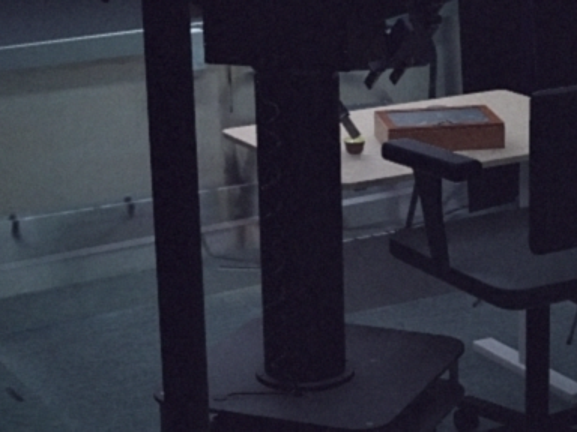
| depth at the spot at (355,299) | 4.07 m |
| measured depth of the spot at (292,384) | 3.30 m |
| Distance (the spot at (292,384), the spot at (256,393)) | 0.07 m |
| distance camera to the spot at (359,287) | 4.07 m |
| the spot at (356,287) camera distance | 4.07 m |
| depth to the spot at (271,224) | 3.20 m |
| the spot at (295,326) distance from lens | 3.27 m |
